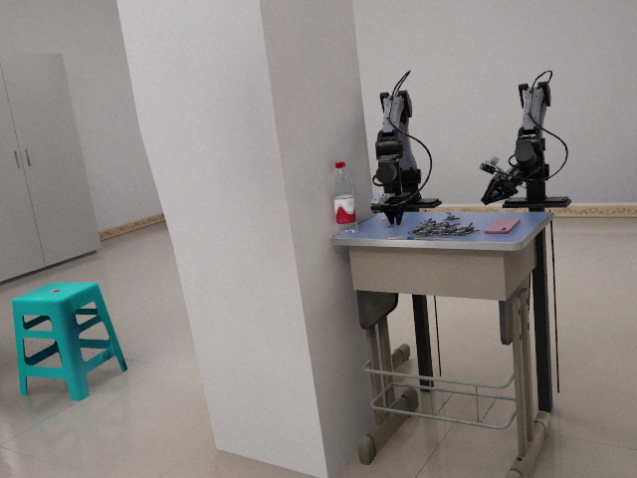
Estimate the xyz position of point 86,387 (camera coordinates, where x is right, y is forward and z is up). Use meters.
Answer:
(-1.058, 2.912, -0.677)

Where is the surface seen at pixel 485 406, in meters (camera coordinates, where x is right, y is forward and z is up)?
(0.628, 2.408, -0.631)

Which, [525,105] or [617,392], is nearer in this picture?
[525,105]

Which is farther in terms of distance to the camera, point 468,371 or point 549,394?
point 468,371

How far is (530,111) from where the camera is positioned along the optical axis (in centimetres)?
206.3

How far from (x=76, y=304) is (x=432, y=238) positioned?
1.805 meters

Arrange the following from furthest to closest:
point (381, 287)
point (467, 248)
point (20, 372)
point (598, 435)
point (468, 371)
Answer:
point (20, 372)
point (468, 371)
point (598, 435)
point (381, 287)
point (467, 248)

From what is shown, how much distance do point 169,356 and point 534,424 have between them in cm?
188.0

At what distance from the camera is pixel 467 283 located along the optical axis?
183.7 centimetres

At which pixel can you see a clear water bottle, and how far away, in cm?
(343, 215), 202.3 cm

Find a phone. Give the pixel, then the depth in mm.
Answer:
(500,228), 1839 mm

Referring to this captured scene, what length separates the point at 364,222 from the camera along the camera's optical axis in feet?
7.181

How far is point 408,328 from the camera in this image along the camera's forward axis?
3.258 metres

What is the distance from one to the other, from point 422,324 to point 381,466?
0.604m

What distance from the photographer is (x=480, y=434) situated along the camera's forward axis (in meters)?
2.228

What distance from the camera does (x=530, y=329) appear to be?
3.062 meters

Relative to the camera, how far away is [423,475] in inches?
80.28

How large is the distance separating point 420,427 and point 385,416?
15.7 cm

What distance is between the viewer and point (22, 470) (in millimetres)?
2360
